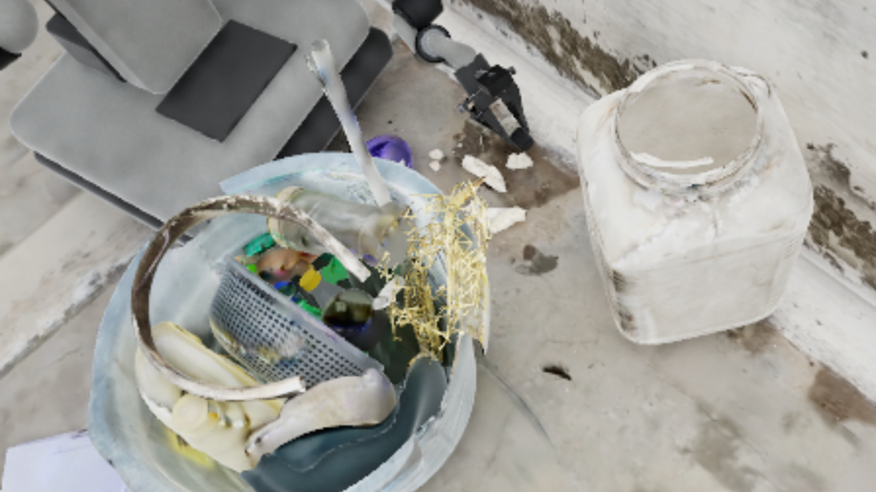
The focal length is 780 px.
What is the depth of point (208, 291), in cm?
111.5
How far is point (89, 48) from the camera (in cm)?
120.0
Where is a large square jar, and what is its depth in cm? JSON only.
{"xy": [714, 136], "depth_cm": 103.4}
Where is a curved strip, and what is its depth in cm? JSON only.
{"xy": [144, 324], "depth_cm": 89.7}
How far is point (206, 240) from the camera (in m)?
1.07
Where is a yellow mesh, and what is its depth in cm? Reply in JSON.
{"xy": [463, 195], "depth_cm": 87.4}
